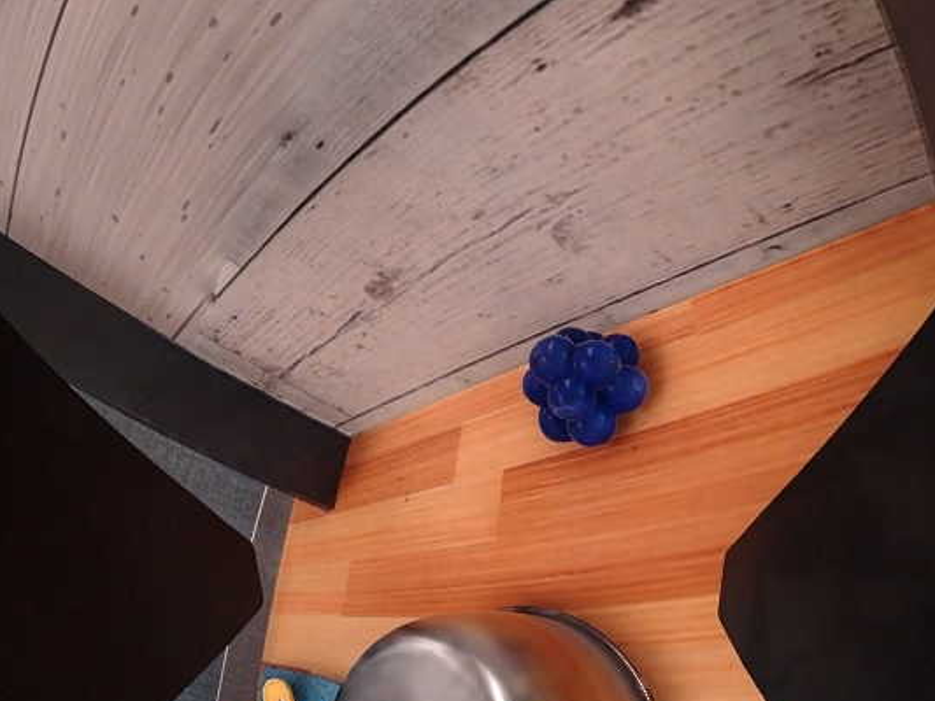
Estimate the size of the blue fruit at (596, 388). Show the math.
Physical span ~ 4.5 cm
Opposite edges: (523, 378), (646, 396)
Apparent span = sqrt((646 - 523)**2 + (396 - 378)**2) = 124 px
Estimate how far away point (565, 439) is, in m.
0.21
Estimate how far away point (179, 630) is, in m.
0.06
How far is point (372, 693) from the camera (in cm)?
15.1
